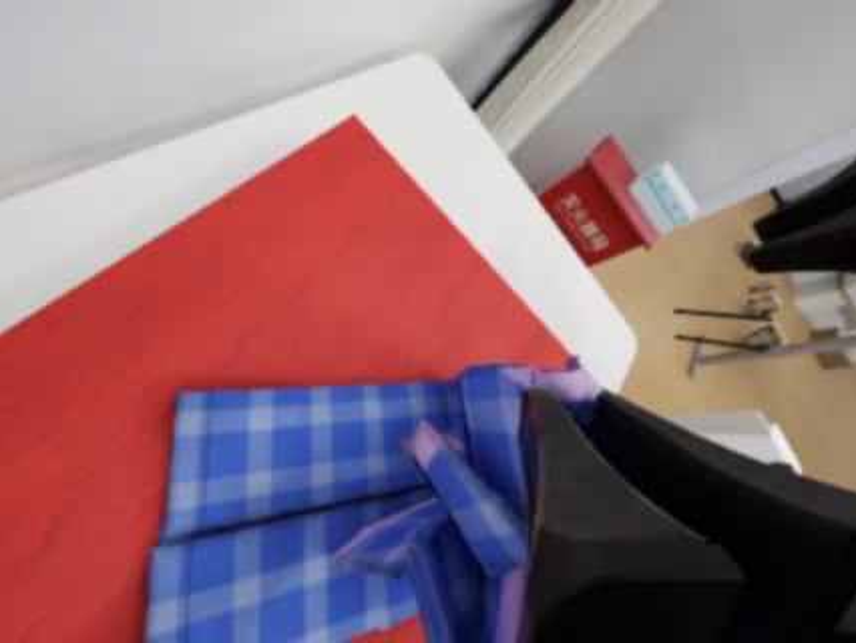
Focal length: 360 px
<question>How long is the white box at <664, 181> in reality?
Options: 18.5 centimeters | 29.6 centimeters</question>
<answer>18.5 centimeters</answer>
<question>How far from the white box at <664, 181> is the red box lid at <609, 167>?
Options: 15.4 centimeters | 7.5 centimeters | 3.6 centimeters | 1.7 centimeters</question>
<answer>15.4 centimeters</answer>
